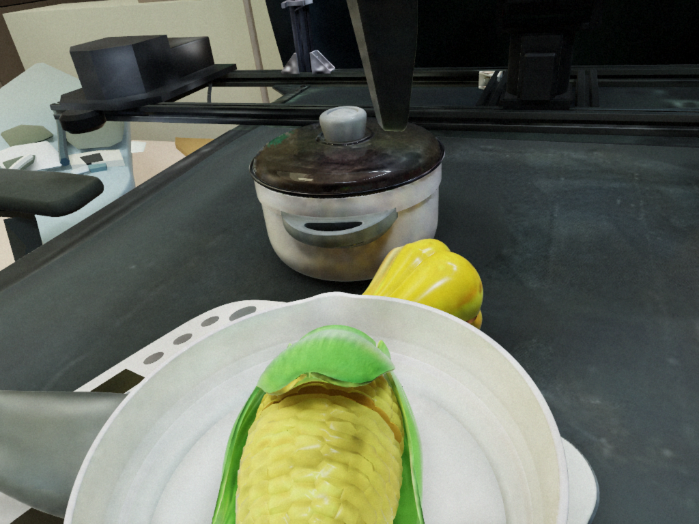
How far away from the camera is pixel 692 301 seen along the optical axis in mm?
257

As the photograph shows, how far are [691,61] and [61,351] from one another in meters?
0.672

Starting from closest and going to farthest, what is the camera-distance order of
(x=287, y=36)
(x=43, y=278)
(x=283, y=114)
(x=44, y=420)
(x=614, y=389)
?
(x=44, y=420) → (x=614, y=389) → (x=43, y=278) → (x=283, y=114) → (x=287, y=36)

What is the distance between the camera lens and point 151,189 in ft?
1.475

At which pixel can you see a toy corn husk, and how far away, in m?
(327, 364), 0.108 m

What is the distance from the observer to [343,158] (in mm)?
271

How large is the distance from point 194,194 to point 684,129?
0.419 meters

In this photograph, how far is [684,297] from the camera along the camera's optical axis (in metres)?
0.260

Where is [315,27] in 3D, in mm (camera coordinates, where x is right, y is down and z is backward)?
(-46, -323, -708)

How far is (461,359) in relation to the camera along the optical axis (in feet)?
0.522

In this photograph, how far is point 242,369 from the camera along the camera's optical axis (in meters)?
0.175

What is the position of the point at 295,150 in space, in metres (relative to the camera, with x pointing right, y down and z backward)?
(-0.030, -0.063, -0.288)

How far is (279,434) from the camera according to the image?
0.110 metres

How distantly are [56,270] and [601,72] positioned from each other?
0.584 m

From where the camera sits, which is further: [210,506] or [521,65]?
[521,65]

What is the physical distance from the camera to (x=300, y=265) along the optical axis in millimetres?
293

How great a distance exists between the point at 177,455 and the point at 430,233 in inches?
7.50

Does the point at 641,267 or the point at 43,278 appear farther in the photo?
the point at 43,278
